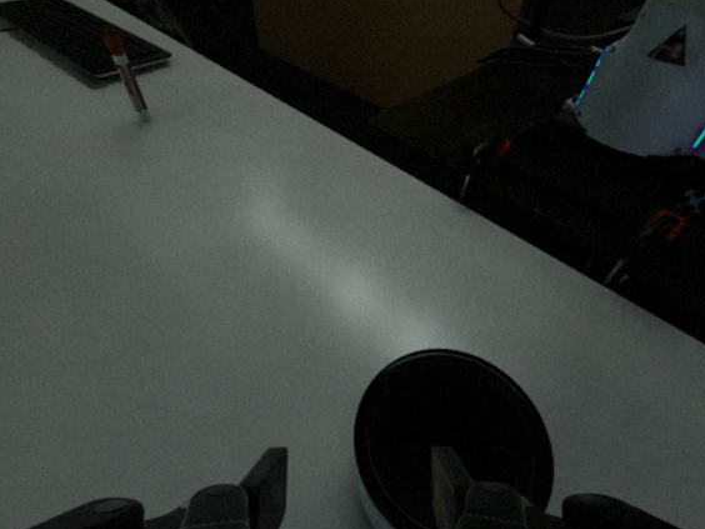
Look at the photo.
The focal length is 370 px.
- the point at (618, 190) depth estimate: 442 millimetres
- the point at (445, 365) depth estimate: 222 millimetres
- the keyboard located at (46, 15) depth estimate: 831 millimetres
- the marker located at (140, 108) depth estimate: 573 millimetres
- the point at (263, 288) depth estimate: 374 millimetres
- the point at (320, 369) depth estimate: 315 millimetres
